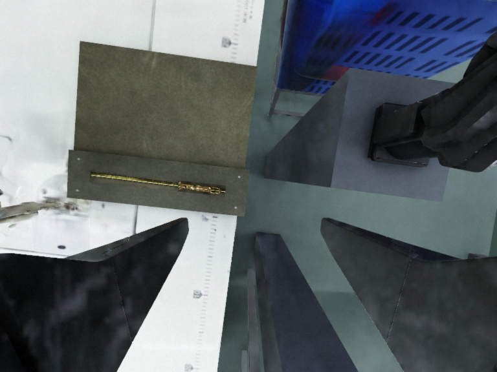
Operator: As seen by the hand camera, should the hand move up or down to line up on the olive slotted strip at pixel (108,162)?
Robot: up
Operator: I'm trying to aim at the olive fabric panel at pixel (193,100) — tell me the sideways and up/down shift. I need it in metres. Count right and up as positive.
Robot: -0.07, 0.10
Operator: Compute the distance along the gripper's forward axis from the finger tips to the olive fabric panel at pixel (193,100). I need it in metres.
Robot: 0.10
Operator: How far the fingers are from the white sewing machine plate at pixel (45,232), in metres?
Robot: 0.26
Operator: teleop check: sideways distance from claw to the olive slotted strip at pixel (108,162), in metres? Use signs: + is right.
Robot: -0.16
Operator: Alignment to pixel (336,119), two components please: lateral and vertical. I need it in metres. Count right and up as positive.
Robot: 0.11, 0.08
Operator: depth of the olive slotted strip at pixel (108,162)
I need it in metres.
Robot: 0.18
Operator: I need the distance between the fingertips and pixel (468,10). I need it in metres.
Robot: 0.44
